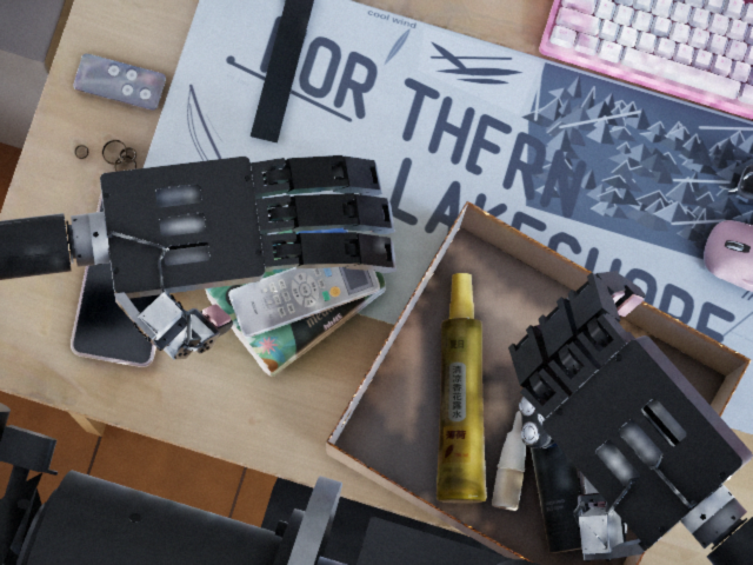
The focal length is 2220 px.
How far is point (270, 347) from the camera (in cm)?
205.8
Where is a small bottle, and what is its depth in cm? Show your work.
Pixel: (505, 490)
Edges: (504, 508), (511, 468)
Span in pixels = √((511 - 504)² + (508 - 468)²) = 41 px
Physical span ≈ 3.7 cm
Distance = focal length · physical span / span in pixels = 2220 · 3.7 / 41 = 200.3 cm
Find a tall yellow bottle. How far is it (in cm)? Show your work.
Pixel: (466, 343)
Edges: (461, 317), (461, 503)
Span in pixels = 503 - 317 = 186 px
Physical span ≈ 17.4 cm
Distance = focal length · physical span / span in pixels = 2220 · 17.4 / 186 = 207.7 cm
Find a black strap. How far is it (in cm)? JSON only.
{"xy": [291, 21], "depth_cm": 216.5}
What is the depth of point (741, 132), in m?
2.16
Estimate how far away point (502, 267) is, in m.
2.12
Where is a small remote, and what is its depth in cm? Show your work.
Pixel: (97, 77)
Edges: (77, 70), (161, 92)
Span in pixels = √((161 - 77)² + (92 - 70)²) = 87 px
Physical span ≈ 8.4 cm
Distance = focal length · physical span / span in pixels = 2220 · 8.4 / 87 = 214.3 cm
